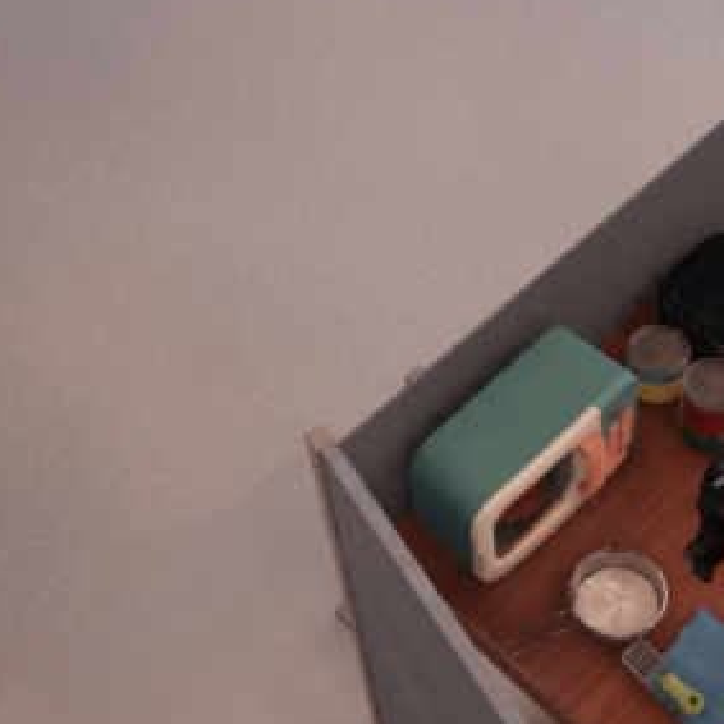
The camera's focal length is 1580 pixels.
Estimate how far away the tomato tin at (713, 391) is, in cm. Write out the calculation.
Physical size ≈ 9.9 cm
Edge pixels: (705, 450), (718, 358)
Size in the image = √((718 − 705)² + (450 − 358)²) = 93 px
Distance = focal length × physical size ÷ size in the image = 1580 × 9.9 ÷ 93 = 168.2 cm
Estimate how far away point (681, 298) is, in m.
1.735
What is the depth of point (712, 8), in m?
3.077
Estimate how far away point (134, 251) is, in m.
2.742
